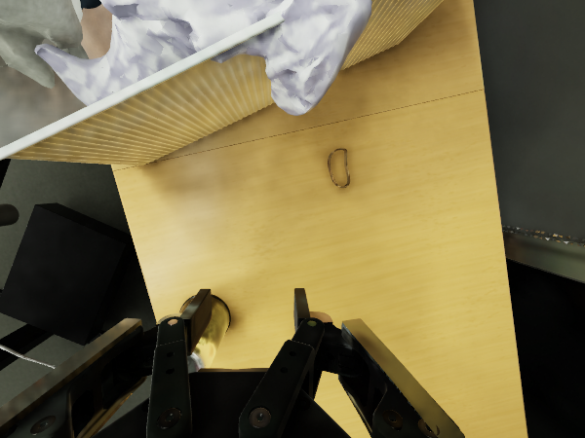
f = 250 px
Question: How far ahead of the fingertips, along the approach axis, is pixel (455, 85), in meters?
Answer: Roughly 0.149 m

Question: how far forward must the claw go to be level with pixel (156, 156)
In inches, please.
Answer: Roughly 4.6 in

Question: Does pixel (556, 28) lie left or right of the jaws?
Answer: Right

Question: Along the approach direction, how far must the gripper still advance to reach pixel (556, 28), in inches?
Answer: Roughly 4.2 in

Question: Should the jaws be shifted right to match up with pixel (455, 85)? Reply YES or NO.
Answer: YES

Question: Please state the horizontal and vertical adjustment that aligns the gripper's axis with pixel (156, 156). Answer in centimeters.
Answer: 11.8 cm to the left, 10.9 cm up

